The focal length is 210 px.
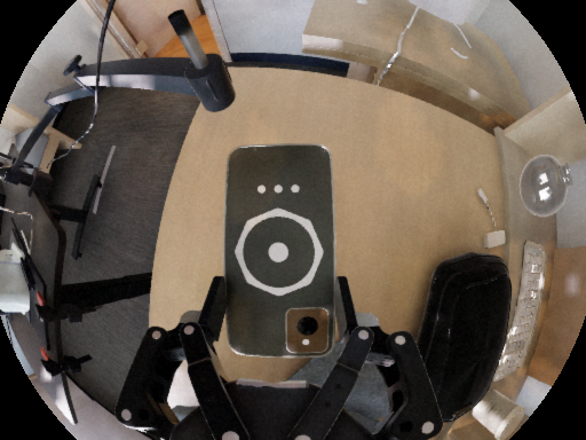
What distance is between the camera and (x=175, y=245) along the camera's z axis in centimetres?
25.3

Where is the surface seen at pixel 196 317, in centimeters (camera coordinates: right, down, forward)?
(-5.3, 5.4, 10.0)

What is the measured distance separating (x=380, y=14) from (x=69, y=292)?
107.8cm

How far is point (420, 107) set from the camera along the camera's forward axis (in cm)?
27.5

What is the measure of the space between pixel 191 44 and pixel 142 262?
1.239 meters

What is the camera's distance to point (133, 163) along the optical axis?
105.4 cm

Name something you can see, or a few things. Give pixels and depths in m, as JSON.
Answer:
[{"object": "black bag", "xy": [474, 348], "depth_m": 0.157}, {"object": "white adapter", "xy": [491, 237], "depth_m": 0.232}, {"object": "grey phone", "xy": [286, 225], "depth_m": 0.134}, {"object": "white keyboard", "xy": [530, 251], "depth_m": 0.215}, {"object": "clear glass bulb", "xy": [531, 202], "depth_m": 0.200}]

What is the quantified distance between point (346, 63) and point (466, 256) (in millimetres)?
1298

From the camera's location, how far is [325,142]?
0.267m

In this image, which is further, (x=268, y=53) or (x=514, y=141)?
(x=268, y=53)

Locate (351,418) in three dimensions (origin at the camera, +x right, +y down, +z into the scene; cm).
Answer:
(2.4, 8.0, 5.6)

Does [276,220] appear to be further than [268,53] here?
No

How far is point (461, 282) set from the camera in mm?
185

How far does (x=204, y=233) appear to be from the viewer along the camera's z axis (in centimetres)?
25.4

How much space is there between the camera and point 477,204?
25.1 centimetres

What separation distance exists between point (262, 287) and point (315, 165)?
0.087 m

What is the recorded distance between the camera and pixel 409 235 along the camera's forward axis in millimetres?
248

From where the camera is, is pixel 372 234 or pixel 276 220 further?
pixel 372 234
